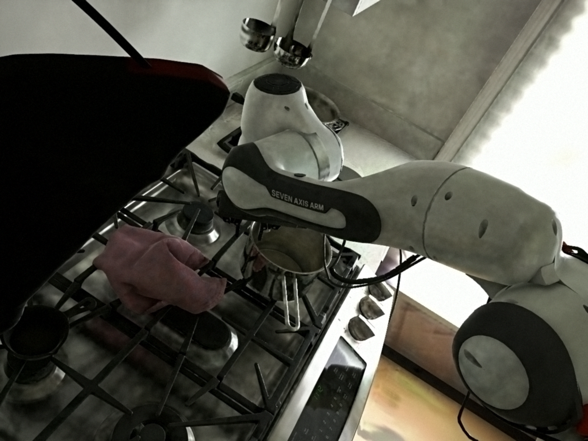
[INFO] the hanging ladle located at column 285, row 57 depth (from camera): 0.985 m
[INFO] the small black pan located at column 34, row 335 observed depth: 0.783 m
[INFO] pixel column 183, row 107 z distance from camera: 0.374 m
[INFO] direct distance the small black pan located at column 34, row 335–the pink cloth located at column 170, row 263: 0.235 m
